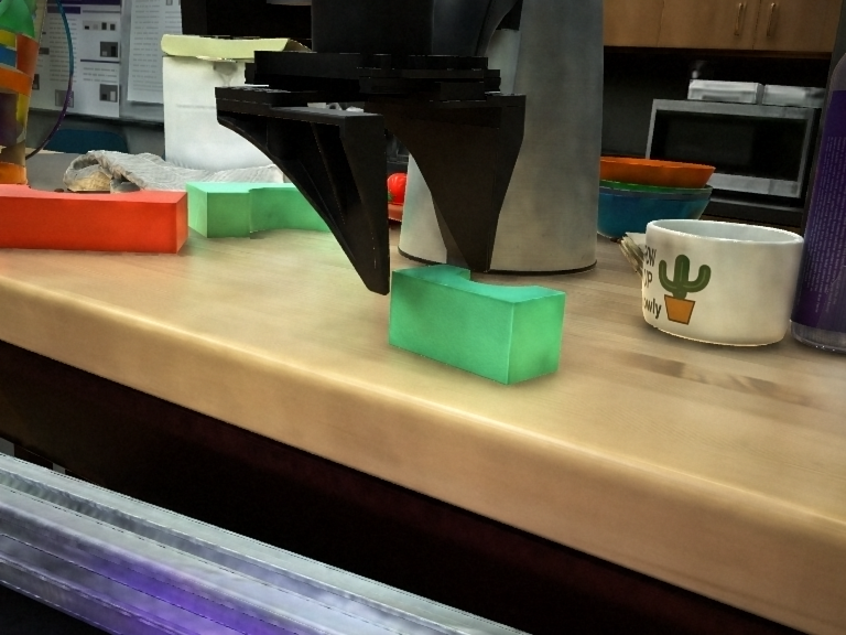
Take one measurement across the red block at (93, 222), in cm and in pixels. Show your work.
Physical size: about 4.2 cm
Edges: (92, 251), (94, 194)
Size in the image = sqrt((94 - 92)^2 + (251 - 194)^2) = 57 px
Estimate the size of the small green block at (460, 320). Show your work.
Physical size: about 8.2 cm
Edges: (390, 304), (560, 344)
Size in the image = sqrt((560 - 390)^2 + (344 - 304)^2) = 175 px
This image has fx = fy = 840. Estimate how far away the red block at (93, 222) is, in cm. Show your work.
Distance = focal length * physical size / size in the image = 840 * 4.2 / 57 = 61.9 cm
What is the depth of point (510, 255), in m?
0.582
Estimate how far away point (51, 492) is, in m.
0.249
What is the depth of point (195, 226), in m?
0.697
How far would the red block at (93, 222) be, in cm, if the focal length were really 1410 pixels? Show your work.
Distance = focal length * physical size / size in the image = 1410 * 4.2 / 57 = 103.9 cm
